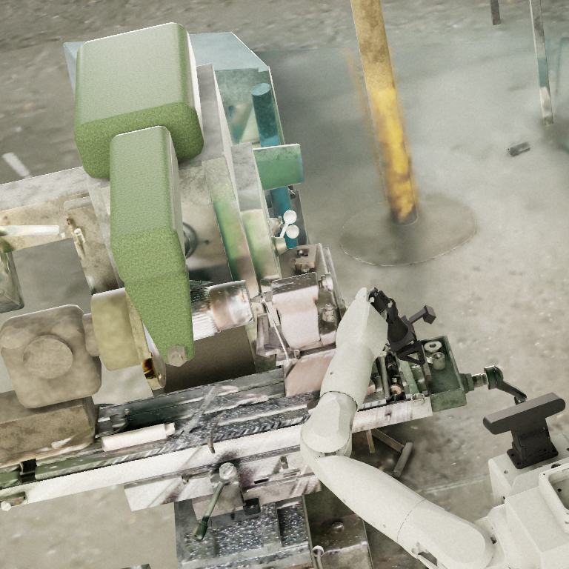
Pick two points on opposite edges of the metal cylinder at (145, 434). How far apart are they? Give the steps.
Actual span ≈ 19.3 cm
Edge pixels: (101, 444), (175, 428)
Span in pixels = √((175 − 101)² + (444 − 428)²) = 76 px
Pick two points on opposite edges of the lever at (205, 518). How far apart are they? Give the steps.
Actual span ≈ 15.5 cm
Edge pixels: (195, 540), (223, 483)
Span in pixels = √((223 − 195)² + (540 − 483)²) = 64 px
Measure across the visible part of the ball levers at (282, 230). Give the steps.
Actual span ≈ 13.0 cm
Edge pixels: (275, 255), (289, 210)
Span in pixels = √((289 − 275)² + (255 − 210)²) = 47 px
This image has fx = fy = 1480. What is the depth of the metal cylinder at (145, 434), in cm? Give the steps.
Distance from the camera = focal length × actual span / span in pixels = 1480 × 19.3 / 76 = 375.8 cm
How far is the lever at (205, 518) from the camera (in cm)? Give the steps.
Distance from the camera = focal length × actual span / span in pixels = 1480 × 15.5 / 64 = 358.4 cm
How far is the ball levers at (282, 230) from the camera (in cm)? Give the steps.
Distance from the camera = focal length × actual span / span in pixels = 1480 × 13.0 / 47 = 409.4 cm
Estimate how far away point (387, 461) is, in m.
5.08
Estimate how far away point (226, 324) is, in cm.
372.4
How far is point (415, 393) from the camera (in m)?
3.74
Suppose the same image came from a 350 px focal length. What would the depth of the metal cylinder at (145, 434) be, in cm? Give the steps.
Distance from the camera = focal length × actual span / span in pixels = 350 × 19.3 / 76 = 88.9 cm
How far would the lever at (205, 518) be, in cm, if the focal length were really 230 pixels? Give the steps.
Distance from the camera = focal length × actual span / span in pixels = 230 × 15.5 / 64 = 55.7 cm
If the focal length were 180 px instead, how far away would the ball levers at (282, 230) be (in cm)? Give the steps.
Distance from the camera = focal length × actual span / span in pixels = 180 × 13.0 / 47 = 49.8 cm
